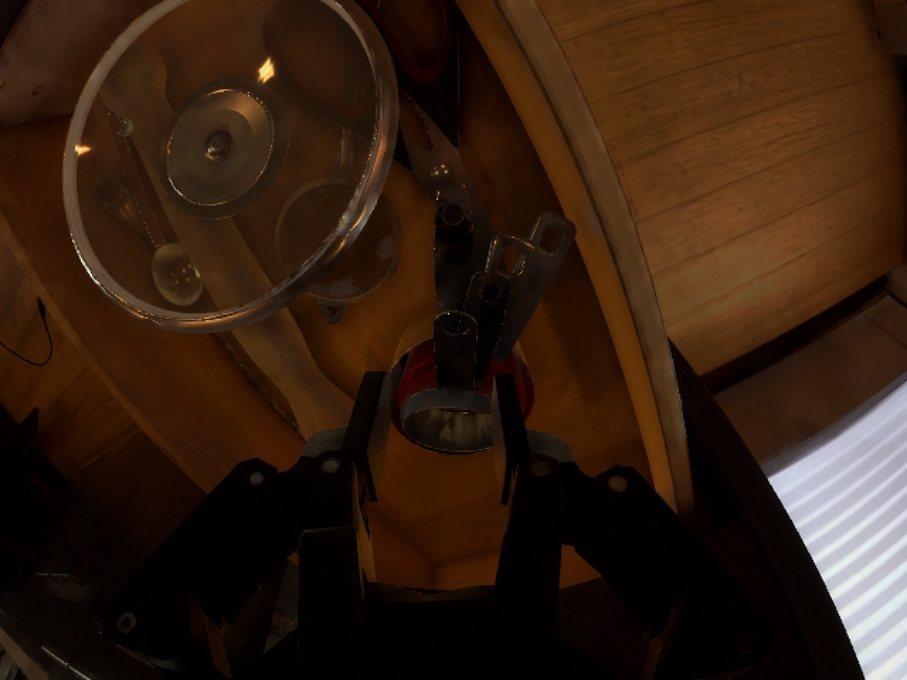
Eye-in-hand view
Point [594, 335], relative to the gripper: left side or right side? right
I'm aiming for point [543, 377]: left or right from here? right
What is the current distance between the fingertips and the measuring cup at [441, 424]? 11.8 cm
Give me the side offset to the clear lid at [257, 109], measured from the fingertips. left: 8.5 cm
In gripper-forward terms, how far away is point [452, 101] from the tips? 9.9 cm
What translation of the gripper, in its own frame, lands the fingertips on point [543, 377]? right: 6.5 cm / down: 7.4 cm / forward: 11.1 cm
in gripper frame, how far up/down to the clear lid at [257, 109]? up: 9.8 cm
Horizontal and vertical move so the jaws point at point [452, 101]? right: 0.4 cm / up: 9.5 cm
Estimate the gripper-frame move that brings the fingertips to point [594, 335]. right: 9.5 cm / down: 4.1 cm / forward: 11.1 cm
